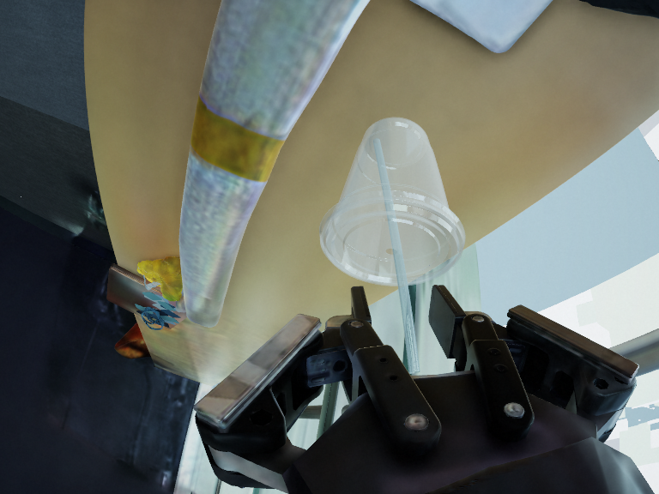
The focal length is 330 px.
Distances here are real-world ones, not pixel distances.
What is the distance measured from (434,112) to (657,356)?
0.29 m

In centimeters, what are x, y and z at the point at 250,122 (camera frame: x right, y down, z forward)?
(-4.6, -7.3, 18.0)

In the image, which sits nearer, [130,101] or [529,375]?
[529,375]

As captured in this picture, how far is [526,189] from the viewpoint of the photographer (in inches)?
10.93

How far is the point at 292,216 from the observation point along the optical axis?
37.6cm

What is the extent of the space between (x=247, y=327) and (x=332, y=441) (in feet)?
2.40

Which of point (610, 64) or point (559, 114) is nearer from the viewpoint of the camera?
point (610, 64)

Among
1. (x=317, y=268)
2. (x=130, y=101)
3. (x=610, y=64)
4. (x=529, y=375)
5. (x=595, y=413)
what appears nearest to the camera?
(x=595, y=413)

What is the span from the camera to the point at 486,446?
0.06m

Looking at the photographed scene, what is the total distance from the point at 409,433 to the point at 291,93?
0.16 metres

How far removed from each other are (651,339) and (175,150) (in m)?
0.50

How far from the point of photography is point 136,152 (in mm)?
318

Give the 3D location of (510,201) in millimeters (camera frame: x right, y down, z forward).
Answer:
(182, -46, 295)

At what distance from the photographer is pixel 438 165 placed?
0.916ft

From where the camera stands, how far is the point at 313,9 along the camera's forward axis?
11.9cm

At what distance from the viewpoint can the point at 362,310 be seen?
0.14 m

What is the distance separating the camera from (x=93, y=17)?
181 mm
